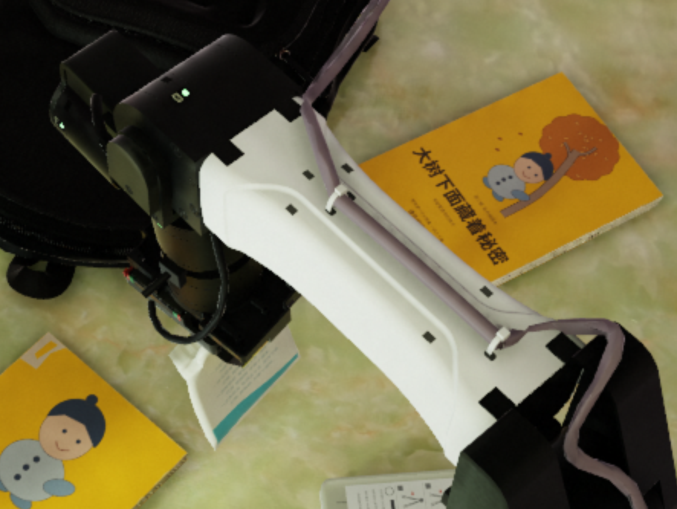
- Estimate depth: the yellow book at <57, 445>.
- 0.942 metres
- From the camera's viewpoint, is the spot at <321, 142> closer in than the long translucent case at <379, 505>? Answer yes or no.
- Yes
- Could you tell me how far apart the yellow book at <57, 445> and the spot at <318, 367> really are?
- 0.203 metres
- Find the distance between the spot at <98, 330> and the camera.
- 1.006 metres
